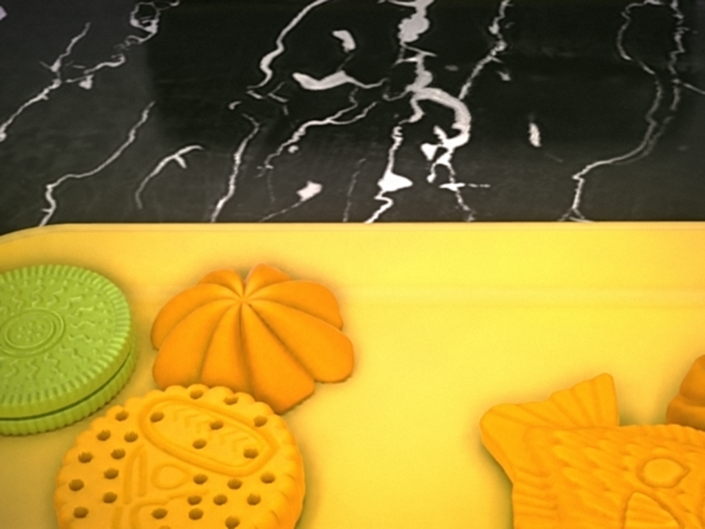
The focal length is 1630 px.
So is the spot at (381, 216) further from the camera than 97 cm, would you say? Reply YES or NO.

NO

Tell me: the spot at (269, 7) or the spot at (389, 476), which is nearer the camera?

spot at (389, 476)

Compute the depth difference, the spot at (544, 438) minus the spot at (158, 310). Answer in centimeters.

-5.9

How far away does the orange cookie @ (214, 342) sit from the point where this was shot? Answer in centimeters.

34.6

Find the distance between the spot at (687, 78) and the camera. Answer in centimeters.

43.2

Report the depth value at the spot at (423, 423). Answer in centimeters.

34.1

